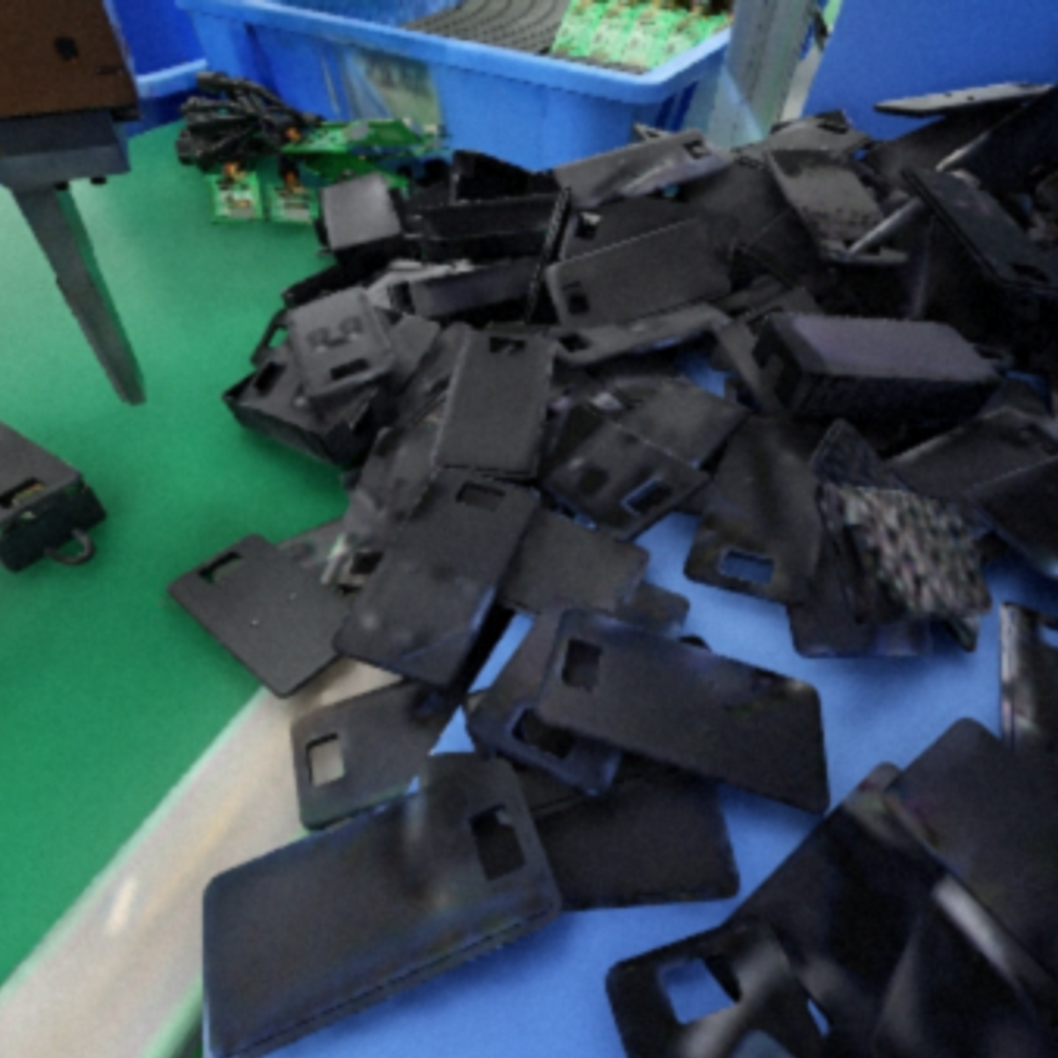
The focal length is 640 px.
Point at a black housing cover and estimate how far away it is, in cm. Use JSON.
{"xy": [285, 638], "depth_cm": 19.3}
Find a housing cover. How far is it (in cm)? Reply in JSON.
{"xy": [429, 613], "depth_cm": 16.9}
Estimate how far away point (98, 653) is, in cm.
19.7
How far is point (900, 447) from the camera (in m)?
0.224
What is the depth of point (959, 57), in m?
0.292
